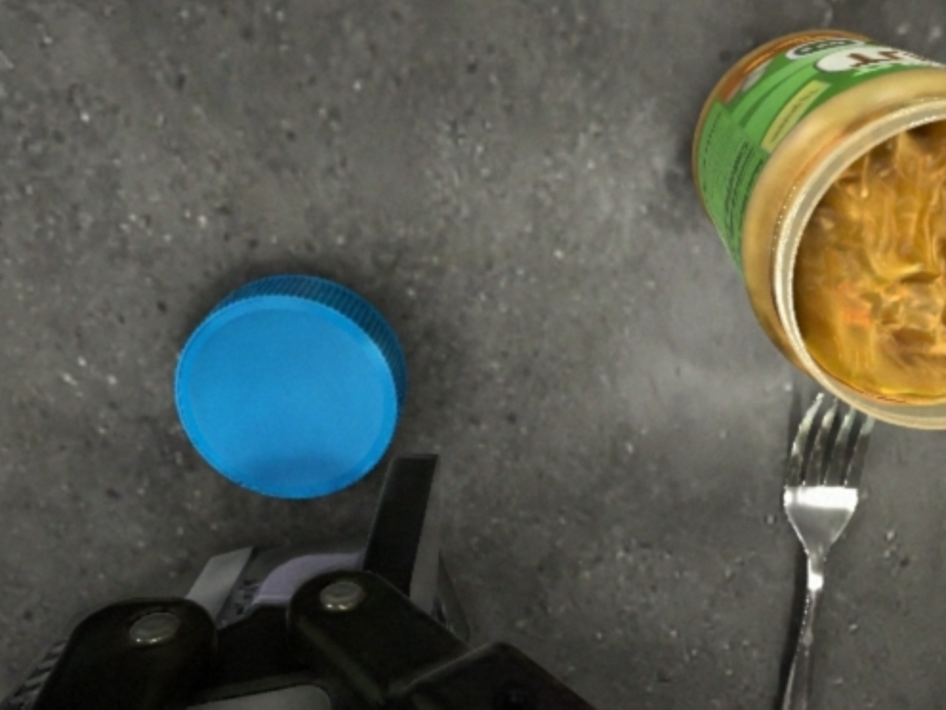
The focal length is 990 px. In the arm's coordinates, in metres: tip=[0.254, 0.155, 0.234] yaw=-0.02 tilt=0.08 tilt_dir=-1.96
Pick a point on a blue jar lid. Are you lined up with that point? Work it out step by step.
Blue jar lid: at (300, 407)
Where the gripper would land: (637, 228)
Gap right in the image ≈ -0.106 m
Gap up in the image ≈ -0.060 m
Image right, in the arm's axes = (cos(yaw), sin(yaw)) = (cos(-0.02), sin(-0.02)) = (1.000, -0.020)
Image up, in the arm's axes = (-sin(yaw), cos(yaw)) = (0.020, 1.000)
Move = gap right × image right + gap up × image up = -0.106 × (1.000, -0.020) + (-0.060) × (0.020, 1.000) = (-0.107, -0.058) m
Target = tip + move = (0.254, 0.155) + (-0.107, -0.058) = (0.147, 0.097) m
Distance to move = √((-0.107)² + (-0.058)²) = 0.122 m
Lined up (within 0.02 m)? 0.122 ≥ 0.02, so no
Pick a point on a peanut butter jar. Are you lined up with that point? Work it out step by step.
Peanut butter jar: at (842, 252)
Where the gripper would land: (637, 228)
Gap right in the image ≈ 0.034 m
Gap up in the image ≈ 0.028 m (as if seen from straight overhead; perspective puts the point's pixel below the landing spot)
Image right, in the arm's axes = (cos(yaw), sin(yaw)) = (cos(-0.02), sin(-0.02)) = (1.000, -0.020)
Image up, in the arm's axes = (-sin(yaw), cos(yaw)) = (0.020, 1.000)
Move = gap right × image right + gap up × image up = 0.034 × (1.000, -0.020) + 0.028 × (0.020, 1.000) = (0.035, 0.027) m
Target = tip + move = (0.254, 0.155) + (0.035, 0.027) = (0.289, 0.182) m
Distance to move = √(0.035² + 0.027²) = 0.044 m
Lined up (within 0.02 m)? 0.044 ≥ 0.02, so no
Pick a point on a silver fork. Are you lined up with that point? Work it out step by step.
Silver fork: at (826, 520)
Where the gripper would land: (637, 228)
Gap right in the image ≈ 0.072 m
Gap up in the image ≈ -0.101 m
Image right, in the arm's axes = (cos(yaw), sin(yaw)) = (cos(-0.02), sin(-0.02)) = (1.000, -0.020)
Image up, in the arm's axes = (-sin(yaw), cos(yaw)) = (0.020, 1.000)
Move = gap right × image right + gap up × image up = 0.072 × (1.000, -0.020) + (-0.101) × (0.020, 1.000) = (0.070, -0.102) m
Target = tip + move = (0.254, 0.155) + (0.070, -0.102) = (0.324, 0.053) m
Distance to move = √(0.070² + (-0.102)²) = 0.124 m
Lined up (within 0.02 m)? 0.124 ≥ 0.02, so no
